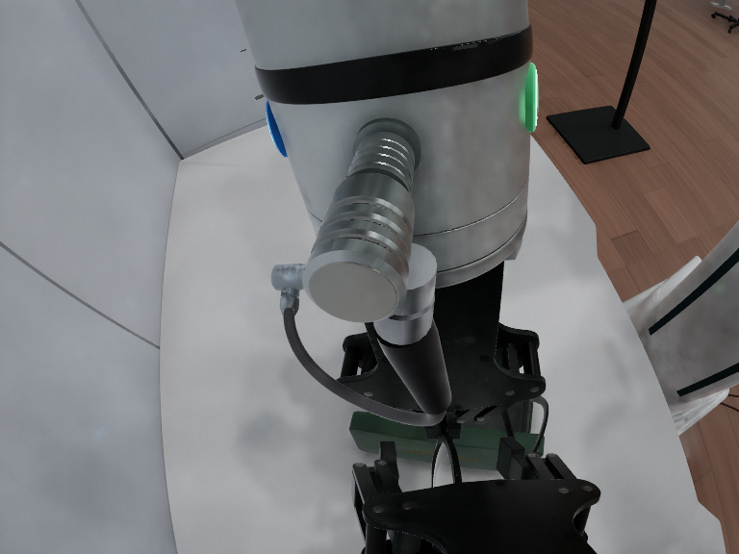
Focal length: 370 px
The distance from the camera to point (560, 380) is 34.4 centimeters.
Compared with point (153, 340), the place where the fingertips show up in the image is lower.
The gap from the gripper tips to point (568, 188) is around 42.3 centimeters.
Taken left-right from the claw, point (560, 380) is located 16.0 centimeters to the right.
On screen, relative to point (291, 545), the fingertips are higher.
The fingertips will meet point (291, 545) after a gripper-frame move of 11.9 centimeters to the left, 17.5 centimeters down and 14.1 centimeters forward.
